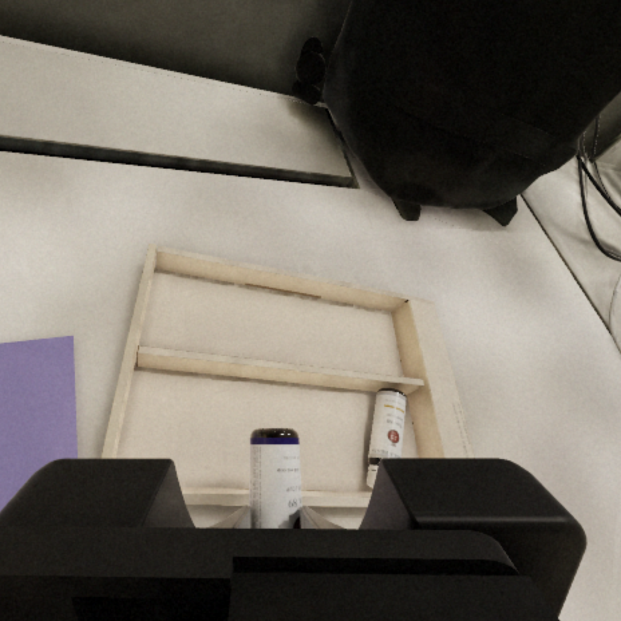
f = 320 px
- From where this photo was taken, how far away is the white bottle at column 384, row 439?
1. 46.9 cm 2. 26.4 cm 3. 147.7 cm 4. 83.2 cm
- 2. 26.4 cm
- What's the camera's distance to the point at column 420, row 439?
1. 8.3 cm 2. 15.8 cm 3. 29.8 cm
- 3. 29.8 cm
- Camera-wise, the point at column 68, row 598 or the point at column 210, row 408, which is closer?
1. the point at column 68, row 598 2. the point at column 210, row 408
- 1. the point at column 68, row 598
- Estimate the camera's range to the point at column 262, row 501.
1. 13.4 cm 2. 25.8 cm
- 1. 13.4 cm
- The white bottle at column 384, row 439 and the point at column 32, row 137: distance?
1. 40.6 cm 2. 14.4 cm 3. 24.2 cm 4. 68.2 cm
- 1. 40.6 cm
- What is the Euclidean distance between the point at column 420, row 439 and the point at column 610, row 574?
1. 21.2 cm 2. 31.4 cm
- 1. 21.2 cm
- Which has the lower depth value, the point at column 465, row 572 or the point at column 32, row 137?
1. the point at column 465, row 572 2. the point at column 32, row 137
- 1. the point at column 465, row 572
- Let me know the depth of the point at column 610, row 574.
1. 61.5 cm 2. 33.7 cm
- 2. 33.7 cm
